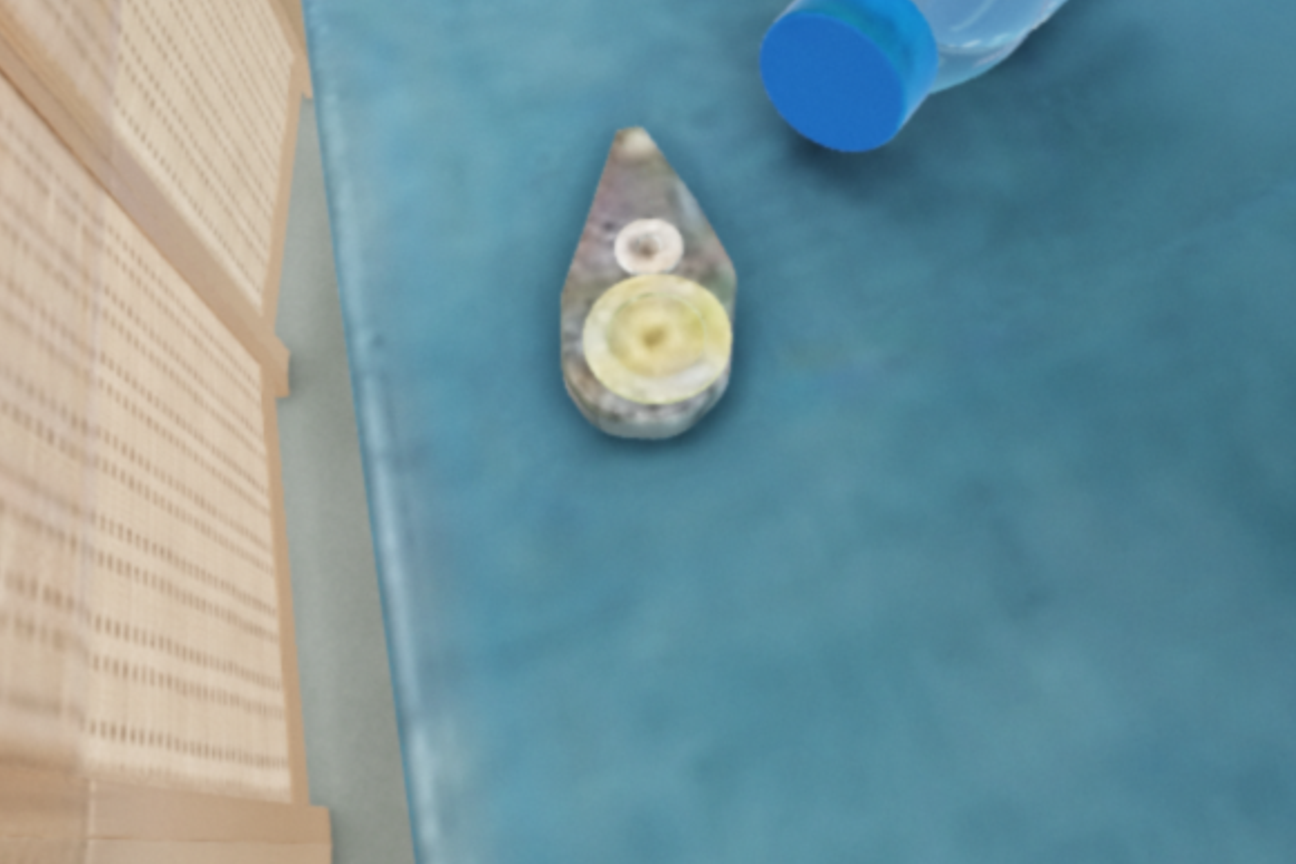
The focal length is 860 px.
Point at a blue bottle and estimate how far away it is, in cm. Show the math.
Position in the image: (834, 36)
Endpoints: (790, 6), (909, 117)
Size in pixels = √((909 - 790)² + (117 - 6)²) = 163 px
Actual size ≈ 3.9 cm
Distance = focal length · actual size / size in pixels = 860 · 3.9 / 163 = 20.6 cm
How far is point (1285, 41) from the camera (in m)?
0.256
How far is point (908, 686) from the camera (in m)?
0.179
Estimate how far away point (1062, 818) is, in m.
0.166
